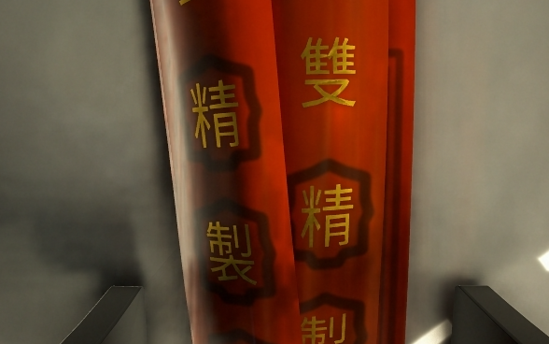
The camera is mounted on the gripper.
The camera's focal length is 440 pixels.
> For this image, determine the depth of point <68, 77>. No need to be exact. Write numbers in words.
ten centimetres
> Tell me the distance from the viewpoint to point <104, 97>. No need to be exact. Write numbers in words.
ten centimetres
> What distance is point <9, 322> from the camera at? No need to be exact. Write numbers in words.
ten centimetres
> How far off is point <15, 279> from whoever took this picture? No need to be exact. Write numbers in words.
ten centimetres
